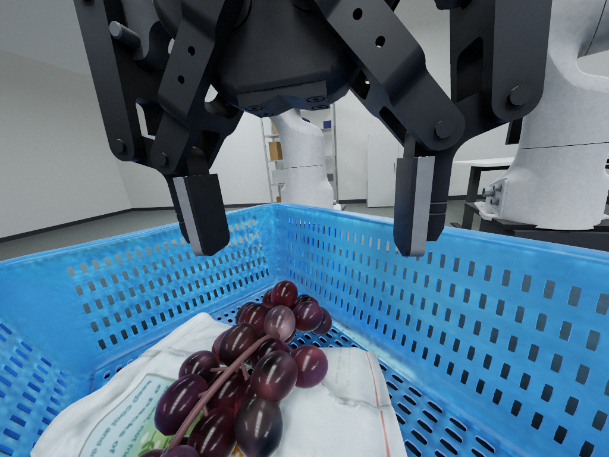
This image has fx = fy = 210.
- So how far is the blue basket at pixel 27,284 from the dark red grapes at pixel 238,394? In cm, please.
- roughly 18.9 cm
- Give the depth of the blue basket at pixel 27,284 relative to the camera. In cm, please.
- roughly 15.2 cm
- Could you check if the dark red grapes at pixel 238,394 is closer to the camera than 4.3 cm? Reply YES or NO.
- NO
